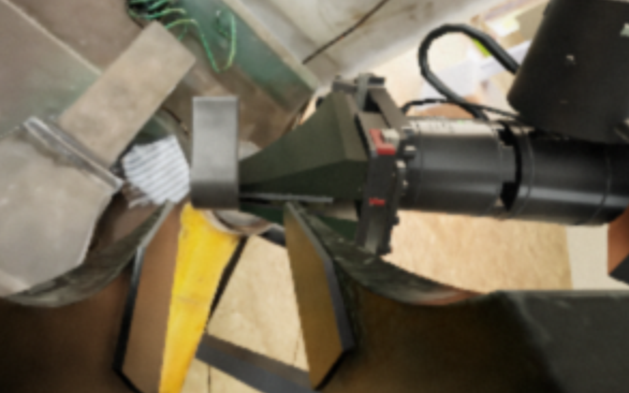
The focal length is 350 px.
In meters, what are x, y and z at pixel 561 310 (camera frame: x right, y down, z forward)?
(0.020, 0.009, 0.041)

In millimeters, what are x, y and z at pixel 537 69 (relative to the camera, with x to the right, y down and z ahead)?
(96, -62, 187)

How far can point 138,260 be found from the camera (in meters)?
0.09

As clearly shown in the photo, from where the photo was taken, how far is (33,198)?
0.19 m

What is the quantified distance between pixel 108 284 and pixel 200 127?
94 millimetres

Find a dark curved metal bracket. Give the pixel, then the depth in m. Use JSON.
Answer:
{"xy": [222, 177], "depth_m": 0.148}

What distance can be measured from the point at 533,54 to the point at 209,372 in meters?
1.45

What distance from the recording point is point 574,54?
172 mm

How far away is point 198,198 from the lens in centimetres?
15.0

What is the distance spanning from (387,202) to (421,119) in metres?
0.06

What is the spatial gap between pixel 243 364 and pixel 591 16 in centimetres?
72.9

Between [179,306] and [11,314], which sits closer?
[11,314]

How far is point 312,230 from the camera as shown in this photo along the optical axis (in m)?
0.11

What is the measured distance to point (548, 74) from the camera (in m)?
0.18

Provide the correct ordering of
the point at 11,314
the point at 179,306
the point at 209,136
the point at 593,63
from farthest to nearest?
the point at 179,306 > the point at 593,63 > the point at 209,136 > the point at 11,314

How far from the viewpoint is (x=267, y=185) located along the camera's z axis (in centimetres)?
17.7

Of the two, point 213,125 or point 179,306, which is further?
point 179,306

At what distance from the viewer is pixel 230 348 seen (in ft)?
2.57
